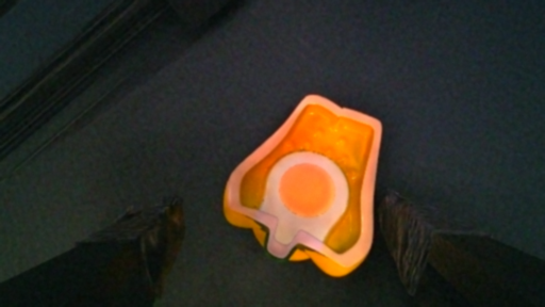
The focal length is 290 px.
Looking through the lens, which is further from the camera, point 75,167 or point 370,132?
point 75,167

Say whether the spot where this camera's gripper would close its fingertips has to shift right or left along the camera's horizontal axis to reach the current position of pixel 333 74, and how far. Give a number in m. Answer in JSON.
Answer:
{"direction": "right", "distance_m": 0.025}

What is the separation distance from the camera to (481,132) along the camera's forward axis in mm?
104

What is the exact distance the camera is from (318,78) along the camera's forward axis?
0.134 metres

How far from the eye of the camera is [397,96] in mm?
118

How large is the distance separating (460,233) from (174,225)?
77 mm

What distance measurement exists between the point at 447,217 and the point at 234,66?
120 millimetres

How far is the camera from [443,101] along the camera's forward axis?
0.112m

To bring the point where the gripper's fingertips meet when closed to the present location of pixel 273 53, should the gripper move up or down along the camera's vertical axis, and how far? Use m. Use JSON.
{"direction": "up", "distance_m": 0.066}

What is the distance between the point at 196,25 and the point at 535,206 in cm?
16.4

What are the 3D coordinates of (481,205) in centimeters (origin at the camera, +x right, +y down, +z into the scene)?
(7.0, 1.7, 9.6)

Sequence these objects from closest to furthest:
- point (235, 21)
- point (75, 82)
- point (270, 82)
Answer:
point (270, 82)
point (235, 21)
point (75, 82)

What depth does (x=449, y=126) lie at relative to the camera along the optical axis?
10.8 centimetres

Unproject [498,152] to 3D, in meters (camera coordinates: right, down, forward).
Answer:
(0.078, 0.000, 0.100)

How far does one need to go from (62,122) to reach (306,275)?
181 millimetres

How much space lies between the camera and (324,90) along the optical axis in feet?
0.429

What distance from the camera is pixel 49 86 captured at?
17.6cm

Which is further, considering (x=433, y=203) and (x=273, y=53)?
(x=273, y=53)

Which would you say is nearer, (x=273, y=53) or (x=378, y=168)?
(x=378, y=168)

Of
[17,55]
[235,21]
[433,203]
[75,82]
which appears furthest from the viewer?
[17,55]

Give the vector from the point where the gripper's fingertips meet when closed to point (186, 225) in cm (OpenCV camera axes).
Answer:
(-4.2, 1.7, 3.1)

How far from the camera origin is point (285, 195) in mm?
91

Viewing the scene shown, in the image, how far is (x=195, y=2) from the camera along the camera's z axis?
0.480 ft

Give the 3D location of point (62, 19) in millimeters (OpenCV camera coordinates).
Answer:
(-169, -107, 232)

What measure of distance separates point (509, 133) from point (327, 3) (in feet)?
0.326

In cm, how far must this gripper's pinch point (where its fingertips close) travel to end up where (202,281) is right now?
5.3

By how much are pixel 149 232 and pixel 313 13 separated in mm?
130
